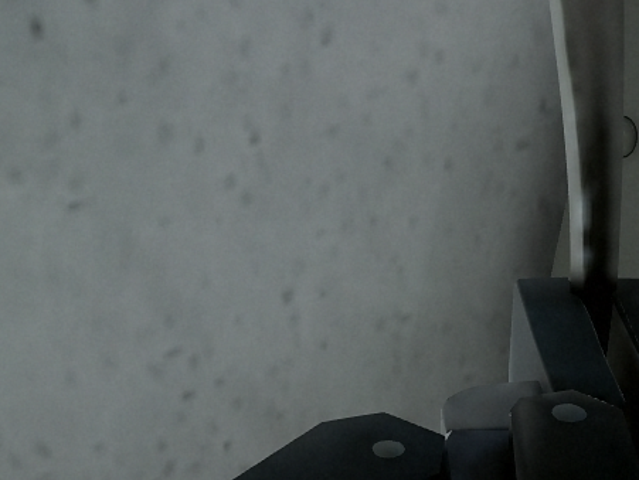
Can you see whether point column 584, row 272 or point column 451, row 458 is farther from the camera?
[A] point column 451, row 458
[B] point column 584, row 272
[B] point column 584, row 272
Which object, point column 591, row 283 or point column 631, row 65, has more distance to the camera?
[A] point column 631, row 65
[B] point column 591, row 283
[A] point column 631, row 65
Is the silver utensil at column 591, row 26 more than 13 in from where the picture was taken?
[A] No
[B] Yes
[A] No
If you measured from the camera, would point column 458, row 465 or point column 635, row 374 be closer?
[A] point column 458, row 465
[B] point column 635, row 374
[A] point column 458, row 465
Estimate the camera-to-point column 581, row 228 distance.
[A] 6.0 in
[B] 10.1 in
[A] 6.0 in
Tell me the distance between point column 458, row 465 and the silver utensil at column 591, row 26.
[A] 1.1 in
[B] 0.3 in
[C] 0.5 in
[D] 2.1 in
[D] 2.1 in
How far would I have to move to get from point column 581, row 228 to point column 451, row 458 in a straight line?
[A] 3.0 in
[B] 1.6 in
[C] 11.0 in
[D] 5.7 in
[B] 1.6 in
